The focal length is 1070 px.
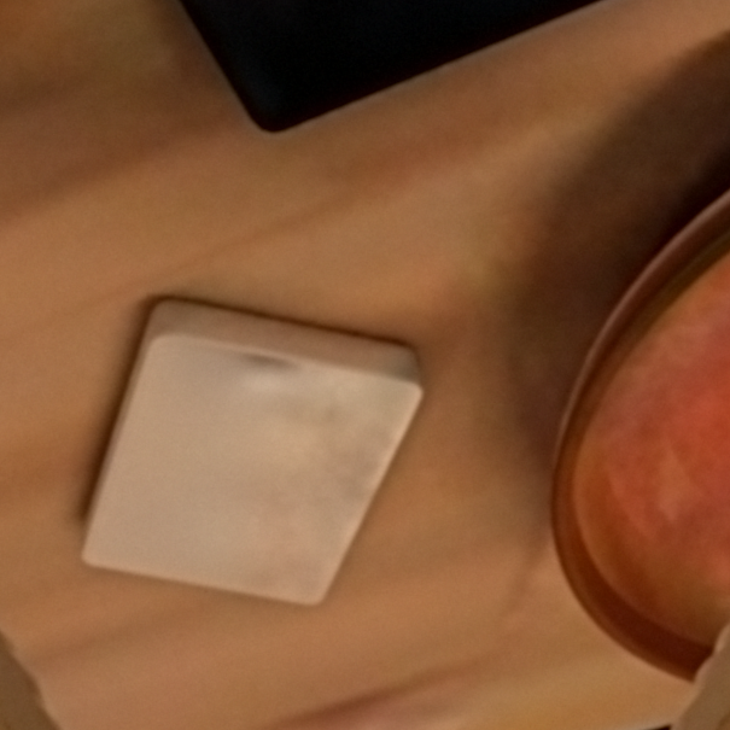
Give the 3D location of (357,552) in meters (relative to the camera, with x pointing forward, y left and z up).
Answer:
(0.350, 0.002, -0.061)

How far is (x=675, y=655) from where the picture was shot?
317 mm

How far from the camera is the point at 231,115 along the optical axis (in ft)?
0.820

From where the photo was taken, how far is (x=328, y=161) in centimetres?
25.9

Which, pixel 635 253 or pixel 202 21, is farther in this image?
pixel 635 253

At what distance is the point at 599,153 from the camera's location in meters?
0.261

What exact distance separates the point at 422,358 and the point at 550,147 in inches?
2.80

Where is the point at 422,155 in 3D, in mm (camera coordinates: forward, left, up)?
(259, -14, 51)

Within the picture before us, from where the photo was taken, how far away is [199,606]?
1.191 ft

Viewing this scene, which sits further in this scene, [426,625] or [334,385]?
[426,625]

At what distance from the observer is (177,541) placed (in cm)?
31.6

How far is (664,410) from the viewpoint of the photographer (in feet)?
0.991

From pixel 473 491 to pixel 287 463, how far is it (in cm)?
6.8

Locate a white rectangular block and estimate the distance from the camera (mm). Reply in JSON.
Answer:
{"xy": [262, 448], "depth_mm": 294}

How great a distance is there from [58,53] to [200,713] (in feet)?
0.852

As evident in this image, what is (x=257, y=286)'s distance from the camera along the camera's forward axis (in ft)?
0.922

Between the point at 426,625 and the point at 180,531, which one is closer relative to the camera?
the point at 180,531

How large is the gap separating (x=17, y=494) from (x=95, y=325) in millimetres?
71
